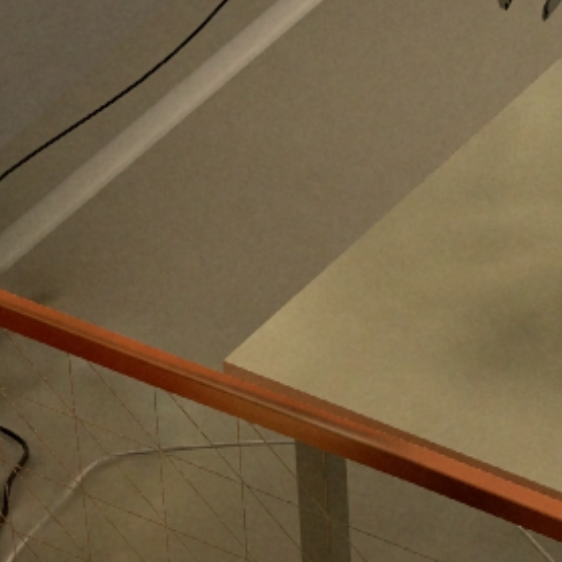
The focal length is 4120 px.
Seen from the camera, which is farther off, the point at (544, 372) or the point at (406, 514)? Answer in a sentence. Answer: Out of the point at (544, 372) and the point at (406, 514), the one further from the camera is the point at (406, 514).
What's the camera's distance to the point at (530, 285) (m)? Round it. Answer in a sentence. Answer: The point at (530, 285) appears at a camera distance of 4.3 metres.
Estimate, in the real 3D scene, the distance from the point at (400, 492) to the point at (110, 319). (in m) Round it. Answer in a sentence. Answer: The distance from the point at (400, 492) to the point at (110, 319) is 0.5 metres.
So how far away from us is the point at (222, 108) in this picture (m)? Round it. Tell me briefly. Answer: The depth of the point at (222, 108) is 5.9 metres.
